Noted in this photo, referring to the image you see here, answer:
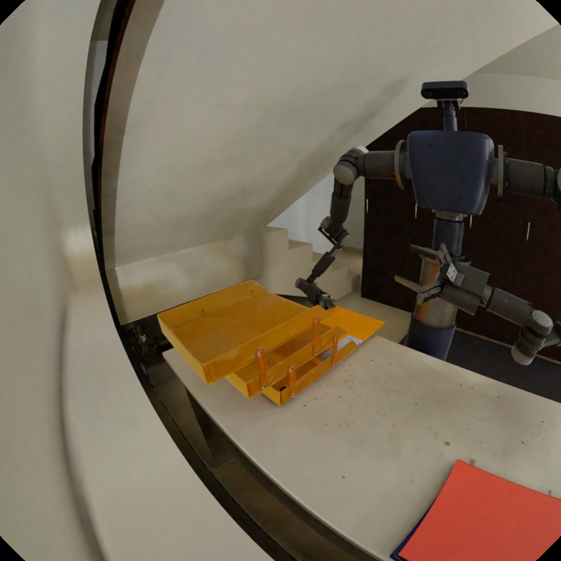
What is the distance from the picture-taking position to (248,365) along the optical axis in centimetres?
61.4

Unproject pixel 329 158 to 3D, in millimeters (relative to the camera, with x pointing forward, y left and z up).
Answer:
(1104, -227, 566)

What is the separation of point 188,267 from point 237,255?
373mm

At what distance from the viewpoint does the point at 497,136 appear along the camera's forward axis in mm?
1329

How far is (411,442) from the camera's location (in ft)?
1.466

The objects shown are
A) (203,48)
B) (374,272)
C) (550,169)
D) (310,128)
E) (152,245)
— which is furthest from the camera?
(374,272)

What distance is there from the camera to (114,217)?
0.814 m

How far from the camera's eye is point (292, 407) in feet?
1.946

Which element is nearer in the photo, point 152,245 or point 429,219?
point 152,245

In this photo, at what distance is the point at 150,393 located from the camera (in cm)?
152.9

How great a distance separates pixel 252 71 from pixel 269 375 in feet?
2.272

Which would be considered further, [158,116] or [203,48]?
[158,116]

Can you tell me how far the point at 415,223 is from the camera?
2.144 meters

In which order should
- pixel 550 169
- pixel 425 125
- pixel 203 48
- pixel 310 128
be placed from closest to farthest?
1. pixel 203 48
2. pixel 550 169
3. pixel 310 128
4. pixel 425 125

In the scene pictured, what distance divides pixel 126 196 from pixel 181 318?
46.7cm

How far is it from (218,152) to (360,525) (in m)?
1.007

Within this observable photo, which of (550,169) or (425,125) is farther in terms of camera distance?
(425,125)

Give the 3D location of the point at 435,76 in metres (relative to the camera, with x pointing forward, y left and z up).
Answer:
(0.623, -0.564, 0.741)

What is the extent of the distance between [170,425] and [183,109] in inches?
60.97

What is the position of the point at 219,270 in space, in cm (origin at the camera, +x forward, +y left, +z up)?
(174.2, 41.5, 6.5)

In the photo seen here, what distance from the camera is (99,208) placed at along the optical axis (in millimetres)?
719

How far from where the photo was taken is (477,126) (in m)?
1.424

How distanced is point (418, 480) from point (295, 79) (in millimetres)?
963
